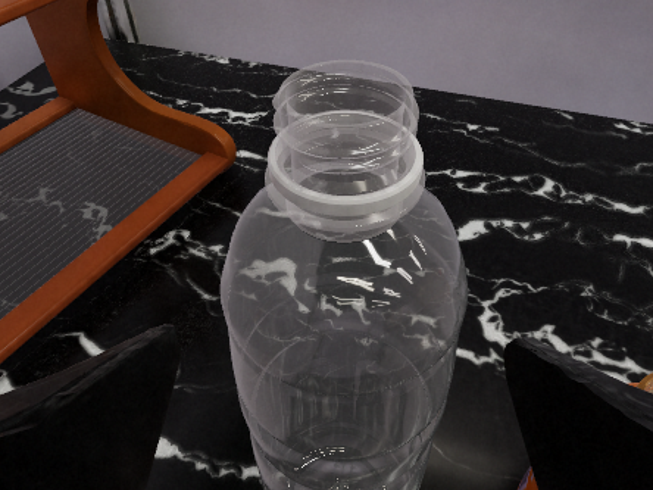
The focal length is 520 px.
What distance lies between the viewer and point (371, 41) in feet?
1.81

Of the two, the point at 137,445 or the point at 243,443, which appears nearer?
the point at 137,445

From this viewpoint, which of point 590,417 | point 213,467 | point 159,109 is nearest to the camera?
point 590,417

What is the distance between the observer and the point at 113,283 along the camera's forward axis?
33.8cm

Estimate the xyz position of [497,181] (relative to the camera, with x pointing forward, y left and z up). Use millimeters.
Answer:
(404, -131, 48)

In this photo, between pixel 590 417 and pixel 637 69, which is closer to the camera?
pixel 590 417

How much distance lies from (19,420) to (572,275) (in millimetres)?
330

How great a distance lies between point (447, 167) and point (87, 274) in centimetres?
27.4

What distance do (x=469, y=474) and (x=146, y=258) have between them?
0.785 ft

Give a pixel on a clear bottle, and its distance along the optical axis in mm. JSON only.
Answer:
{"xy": [340, 421], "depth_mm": 121}

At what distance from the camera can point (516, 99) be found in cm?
54.1

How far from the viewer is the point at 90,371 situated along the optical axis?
0.329ft

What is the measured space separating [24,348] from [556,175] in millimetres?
388

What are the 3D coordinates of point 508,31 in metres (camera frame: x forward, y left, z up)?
(0.499, -0.171, 0.201)

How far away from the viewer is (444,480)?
250 millimetres

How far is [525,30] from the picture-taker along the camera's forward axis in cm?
49.3

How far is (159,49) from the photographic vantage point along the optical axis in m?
0.57

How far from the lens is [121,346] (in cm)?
11.9
